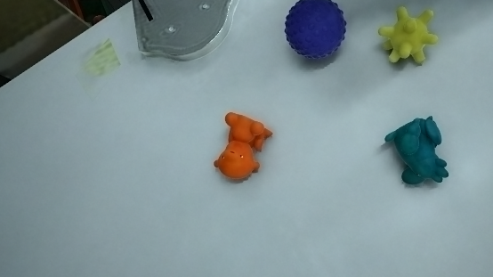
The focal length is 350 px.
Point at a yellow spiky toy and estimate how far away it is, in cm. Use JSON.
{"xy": [406, 39], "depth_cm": 44.8}
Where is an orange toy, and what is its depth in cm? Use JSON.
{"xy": [232, 164], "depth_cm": 45.7}
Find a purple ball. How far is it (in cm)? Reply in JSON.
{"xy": [326, 25], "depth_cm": 45.3}
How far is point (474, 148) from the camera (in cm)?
42.4
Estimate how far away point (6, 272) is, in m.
0.520
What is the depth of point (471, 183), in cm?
41.1
